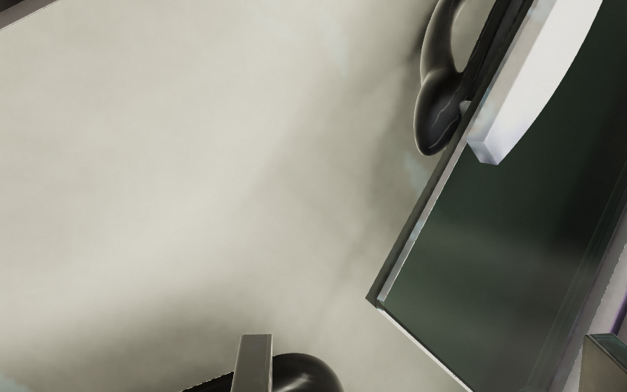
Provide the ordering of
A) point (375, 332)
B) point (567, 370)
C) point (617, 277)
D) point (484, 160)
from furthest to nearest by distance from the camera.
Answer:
1. point (617, 277)
2. point (567, 370)
3. point (375, 332)
4. point (484, 160)

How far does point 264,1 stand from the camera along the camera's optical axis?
205 mm

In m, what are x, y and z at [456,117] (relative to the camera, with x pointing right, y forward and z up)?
(0.046, 0.220, 0.025)

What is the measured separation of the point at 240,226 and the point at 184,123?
0.128 feet

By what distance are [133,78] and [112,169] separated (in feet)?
0.080

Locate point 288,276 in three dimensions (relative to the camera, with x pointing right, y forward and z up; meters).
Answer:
(-0.008, 0.231, -0.027)

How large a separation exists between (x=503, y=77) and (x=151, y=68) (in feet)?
0.356

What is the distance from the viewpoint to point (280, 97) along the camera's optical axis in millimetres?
216

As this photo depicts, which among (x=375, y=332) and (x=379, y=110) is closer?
(x=379, y=110)

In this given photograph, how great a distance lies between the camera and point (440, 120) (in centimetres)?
21.8

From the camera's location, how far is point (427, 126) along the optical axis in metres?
0.218

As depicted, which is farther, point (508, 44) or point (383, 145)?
point (383, 145)

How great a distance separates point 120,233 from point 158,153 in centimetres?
2.4

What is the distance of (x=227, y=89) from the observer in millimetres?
201

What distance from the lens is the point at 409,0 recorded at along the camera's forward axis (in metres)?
0.251

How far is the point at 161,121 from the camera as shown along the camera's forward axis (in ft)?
0.615

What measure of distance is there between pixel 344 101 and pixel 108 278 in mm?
101

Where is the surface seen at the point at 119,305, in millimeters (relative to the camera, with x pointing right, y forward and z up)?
(-54, 188, -30)

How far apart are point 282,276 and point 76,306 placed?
0.073 m

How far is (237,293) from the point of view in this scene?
21.7 centimetres

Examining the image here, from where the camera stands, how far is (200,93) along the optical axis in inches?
7.67

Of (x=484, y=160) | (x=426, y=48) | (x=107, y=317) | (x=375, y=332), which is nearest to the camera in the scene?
(x=107, y=317)

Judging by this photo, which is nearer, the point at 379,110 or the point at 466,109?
the point at 466,109
